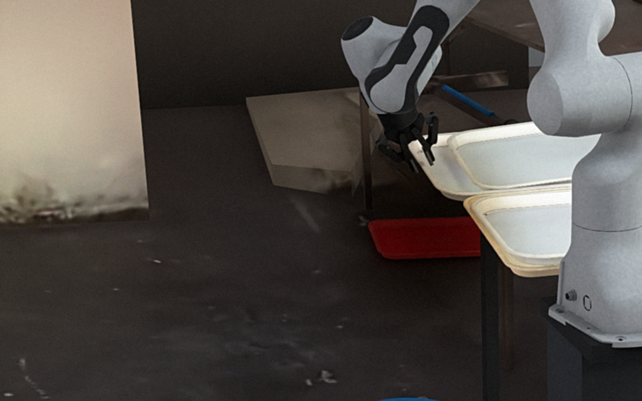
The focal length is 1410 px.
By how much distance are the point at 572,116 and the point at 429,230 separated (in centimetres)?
260.8

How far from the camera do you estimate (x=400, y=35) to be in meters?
2.556

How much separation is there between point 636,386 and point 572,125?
0.422 meters

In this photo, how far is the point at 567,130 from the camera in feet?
6.531

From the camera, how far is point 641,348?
2008 millimetres

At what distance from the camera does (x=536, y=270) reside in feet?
7.557

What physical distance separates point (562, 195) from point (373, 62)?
42.9cm

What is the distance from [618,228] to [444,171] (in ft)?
2.610

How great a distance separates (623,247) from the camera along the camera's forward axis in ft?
6.733

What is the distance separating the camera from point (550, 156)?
283.1cm

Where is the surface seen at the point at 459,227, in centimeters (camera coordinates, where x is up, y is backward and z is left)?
(-8.7, -460.7, -45.5)

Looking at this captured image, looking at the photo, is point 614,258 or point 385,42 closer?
point 614,258

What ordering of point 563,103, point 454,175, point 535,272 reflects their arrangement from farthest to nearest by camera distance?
point 454,175 > point 535,272 > point 563,103

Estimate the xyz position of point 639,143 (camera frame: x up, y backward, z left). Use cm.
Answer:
(8.3, -202.9, -45.9)

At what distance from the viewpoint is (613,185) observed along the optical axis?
202.9cm

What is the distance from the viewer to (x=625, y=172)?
2.028 metres

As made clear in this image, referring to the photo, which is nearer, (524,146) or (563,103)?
(563,103)
